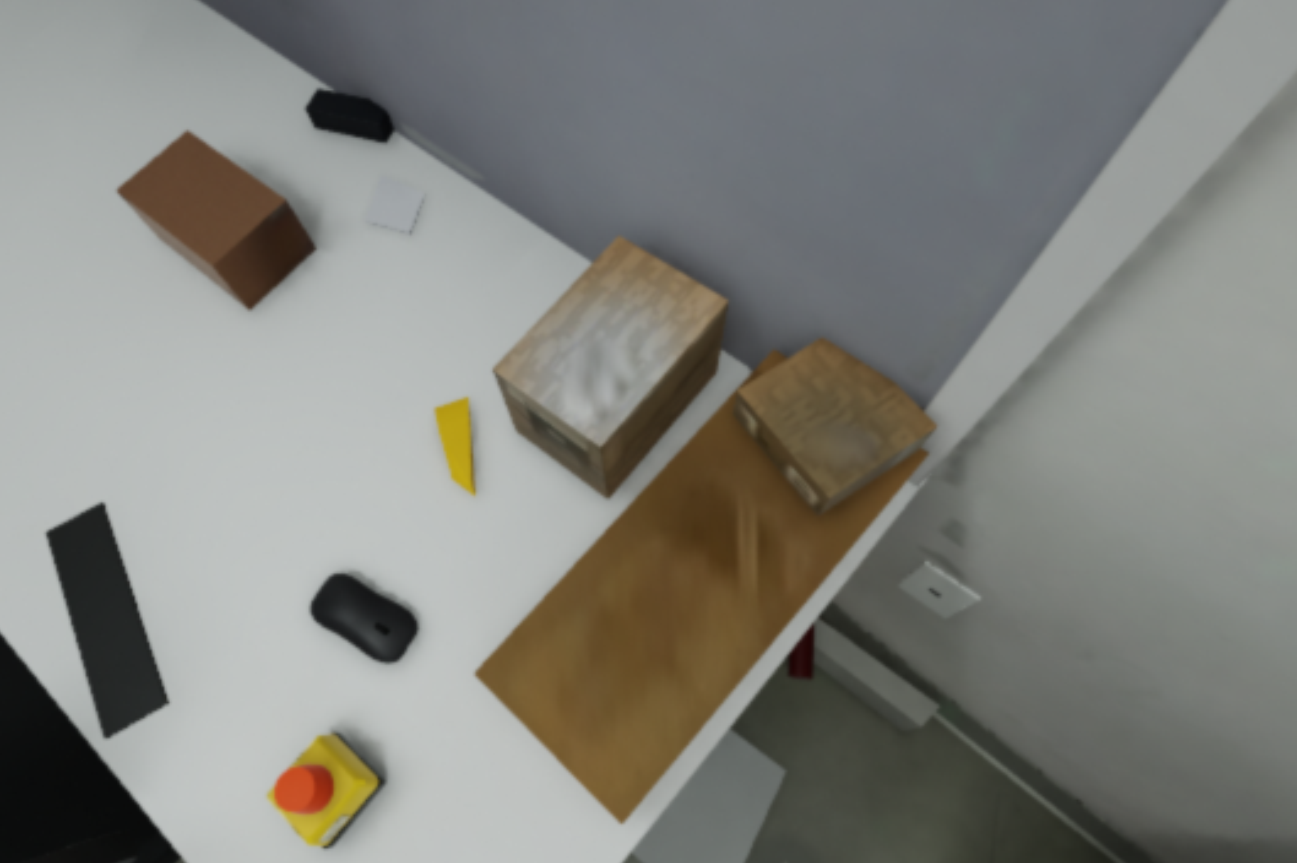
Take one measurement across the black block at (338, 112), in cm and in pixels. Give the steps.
Real size: about 12.5 cm
Edge pixels: (306, 106), (391, 123)
Size in pixels = sqrt((391 - 306)^2 + (123 - 106)^2) = 87 px
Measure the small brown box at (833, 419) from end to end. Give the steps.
Real size: about 13.5 cm
Edge pixels: (784, 360), (879, 474)
Size in pixels = sqrt((879 - 784)^2 + (474 - 360)^2) = 148 px
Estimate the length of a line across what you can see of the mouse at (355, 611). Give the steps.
Real size: about 11.3 cm
Edge pixels: (319, 588), (409, 646)
Size in pixels = sqrt((409 - 319)^2 + (646 - 588)^2) = 107 px
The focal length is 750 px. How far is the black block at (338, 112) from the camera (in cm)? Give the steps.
Depth = focal length * real size / size in pixels = 750 * 12.5 / 87 = 107.8 cm
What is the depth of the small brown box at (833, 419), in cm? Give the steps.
Depth = focal length * real size / size in pixels = 750 * 13.5 / 148 = 68.4 cm
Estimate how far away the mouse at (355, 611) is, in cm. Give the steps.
Depth = focal length * real size / size in pixels = 750 * 11.3 / 107 = 79.2 cm
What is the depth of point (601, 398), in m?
0.700
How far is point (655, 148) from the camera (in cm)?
67.6
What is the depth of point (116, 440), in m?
0.912
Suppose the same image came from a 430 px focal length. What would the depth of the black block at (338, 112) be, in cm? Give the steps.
Depth = focal length * real size / size in pixels = 430 * 12.5 / 87 = 61.8 cm
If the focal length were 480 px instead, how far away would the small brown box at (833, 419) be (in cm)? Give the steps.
Depth = focal length * real size / size in pixels = 480 * 13.5 / 148 = 43.8 cm
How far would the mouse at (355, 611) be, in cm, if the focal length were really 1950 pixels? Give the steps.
Depth = focal length * real size / size in pixels = 1950 * 11.3 / 107 = 205.9 cm
